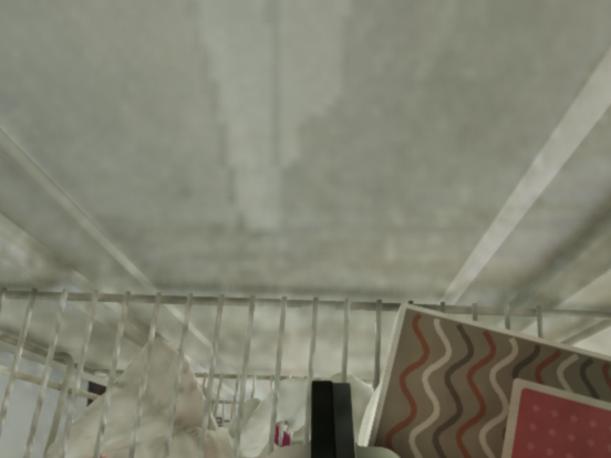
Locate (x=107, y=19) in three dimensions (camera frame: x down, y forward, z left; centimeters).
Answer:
(-3.5, 9.1, 3.3)

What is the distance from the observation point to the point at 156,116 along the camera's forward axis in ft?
0.372

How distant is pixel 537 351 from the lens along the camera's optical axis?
0.155 metres

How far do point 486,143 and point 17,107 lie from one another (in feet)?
0.341

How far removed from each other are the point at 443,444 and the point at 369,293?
0.078m

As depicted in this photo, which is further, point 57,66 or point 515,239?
point 515,239

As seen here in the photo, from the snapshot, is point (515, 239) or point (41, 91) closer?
point (41, 91)

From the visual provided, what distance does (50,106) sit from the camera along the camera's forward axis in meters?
0.113

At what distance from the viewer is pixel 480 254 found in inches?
6.81

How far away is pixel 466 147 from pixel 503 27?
3.3cm

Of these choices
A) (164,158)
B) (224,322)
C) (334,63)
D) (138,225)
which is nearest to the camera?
(334,63)

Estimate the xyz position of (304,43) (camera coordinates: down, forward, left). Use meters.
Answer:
(-0.032, 0.092, 0.000)

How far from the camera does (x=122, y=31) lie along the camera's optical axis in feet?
0.306

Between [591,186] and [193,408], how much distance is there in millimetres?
245

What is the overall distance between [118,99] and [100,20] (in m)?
0.020

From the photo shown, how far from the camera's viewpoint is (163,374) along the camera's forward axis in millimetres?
274

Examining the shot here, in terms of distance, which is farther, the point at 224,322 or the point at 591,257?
the point at 224,322

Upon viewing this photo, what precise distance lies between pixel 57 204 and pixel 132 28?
92mm

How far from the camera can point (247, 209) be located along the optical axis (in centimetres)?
14.9

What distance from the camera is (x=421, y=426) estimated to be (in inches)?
5.75

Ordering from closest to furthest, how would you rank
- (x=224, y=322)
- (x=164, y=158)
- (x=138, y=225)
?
(x=164, y=158), (x=138, y=225), (x=224, y=322)

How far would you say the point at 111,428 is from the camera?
262mm

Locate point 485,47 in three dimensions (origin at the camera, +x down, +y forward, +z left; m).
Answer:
(-0.031, 0.090, -0.032)
